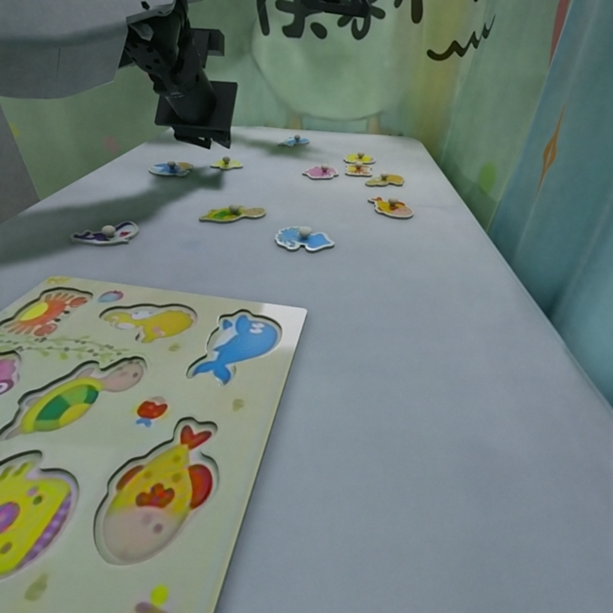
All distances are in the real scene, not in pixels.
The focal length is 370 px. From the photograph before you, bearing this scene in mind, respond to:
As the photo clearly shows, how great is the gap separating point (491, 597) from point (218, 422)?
0.146 m

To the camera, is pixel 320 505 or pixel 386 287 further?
pixel 386 287

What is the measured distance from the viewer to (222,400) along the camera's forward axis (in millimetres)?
216

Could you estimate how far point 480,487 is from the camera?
0.186 metres

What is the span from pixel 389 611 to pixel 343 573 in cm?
2.1

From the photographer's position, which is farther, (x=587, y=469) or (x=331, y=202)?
(x=331, y=202)

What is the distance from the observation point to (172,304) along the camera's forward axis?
0.957ft

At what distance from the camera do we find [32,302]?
0.945 ft

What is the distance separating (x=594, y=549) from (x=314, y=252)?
0.293m

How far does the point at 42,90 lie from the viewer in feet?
1.088

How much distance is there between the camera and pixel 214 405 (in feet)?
0.700

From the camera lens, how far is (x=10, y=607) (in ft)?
0.449

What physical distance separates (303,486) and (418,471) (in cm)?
6.1

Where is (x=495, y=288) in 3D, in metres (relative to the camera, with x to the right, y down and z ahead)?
(0.172, -0.016, 0.334)

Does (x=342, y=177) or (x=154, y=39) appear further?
(x=342, y=177)

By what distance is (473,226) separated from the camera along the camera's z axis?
44.2 centimetres

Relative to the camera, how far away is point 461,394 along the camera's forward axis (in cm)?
23.4

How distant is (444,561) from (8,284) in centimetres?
37.5

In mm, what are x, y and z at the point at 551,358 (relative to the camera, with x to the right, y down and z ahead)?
(175, 37, 262)

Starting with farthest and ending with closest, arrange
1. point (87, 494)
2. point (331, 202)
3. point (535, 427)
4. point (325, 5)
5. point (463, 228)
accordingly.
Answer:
point (325, 5) > point (331, 202) > point (463, 228) > point (535, 427) > point (87, 494)

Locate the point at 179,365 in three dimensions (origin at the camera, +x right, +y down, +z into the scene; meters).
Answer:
(-0.082, 0.038, 0.238)

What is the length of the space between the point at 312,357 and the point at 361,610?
0.462ft

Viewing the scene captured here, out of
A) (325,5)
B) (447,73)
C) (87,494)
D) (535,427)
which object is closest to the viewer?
(87,494)
